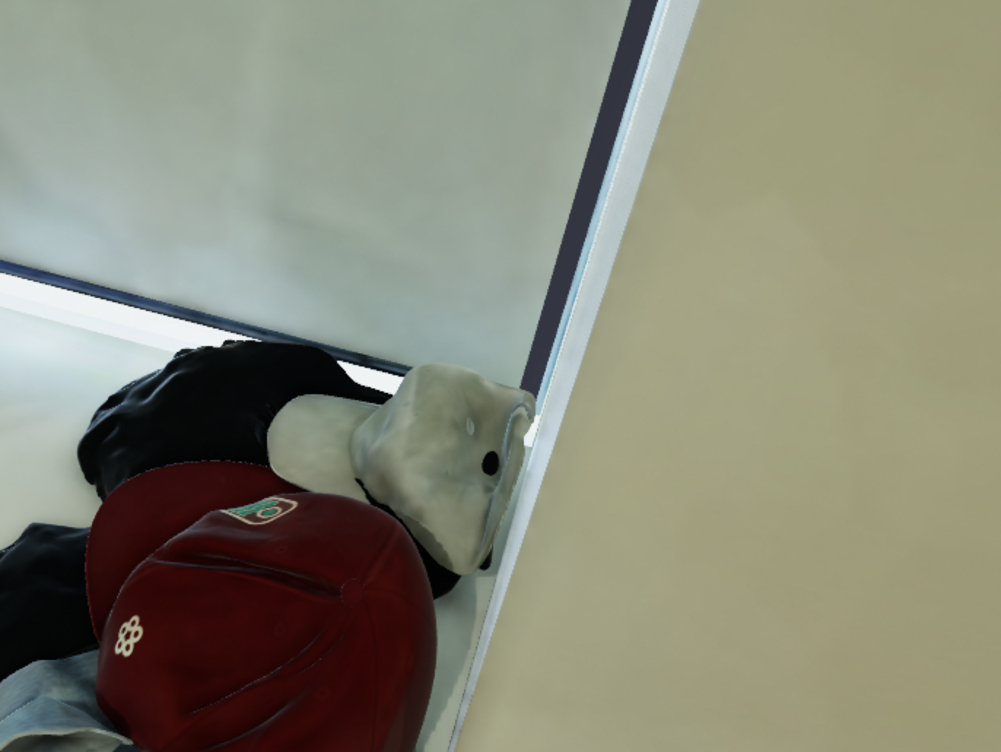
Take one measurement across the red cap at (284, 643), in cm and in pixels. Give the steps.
True span ≈ 19.0 cm
Edge pixels: (99, 643), (437, 643)
Apparent span = 437 − 99 = 338 px
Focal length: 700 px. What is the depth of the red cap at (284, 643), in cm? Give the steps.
Distance from the camera = focal length × true span ÷ apparent span = 700 × 19.0 ÷ 338 = 39.3 cm
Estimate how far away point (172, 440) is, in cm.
55.4
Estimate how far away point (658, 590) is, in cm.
24.9
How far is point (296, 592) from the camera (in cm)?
39.9
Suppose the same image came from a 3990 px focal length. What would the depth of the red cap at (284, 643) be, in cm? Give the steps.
Distance from the camera = focal length × true span ÷ apparent span = 3990 × 19.0 ÷ 338 = 224.3 cm
